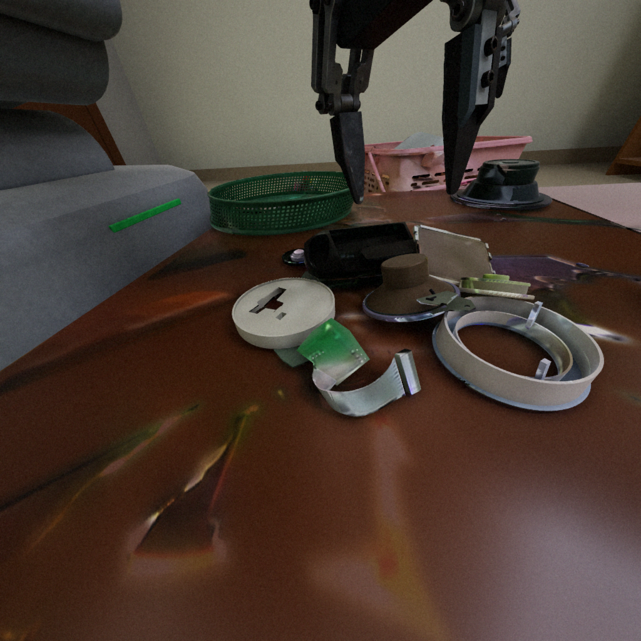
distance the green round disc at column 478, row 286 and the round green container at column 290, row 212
Roughly 260 mm

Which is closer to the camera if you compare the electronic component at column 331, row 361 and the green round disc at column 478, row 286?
The electronic component

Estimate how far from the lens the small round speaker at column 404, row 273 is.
Roughly 162 mm

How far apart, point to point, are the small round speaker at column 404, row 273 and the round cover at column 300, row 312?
Roughly 80 mm

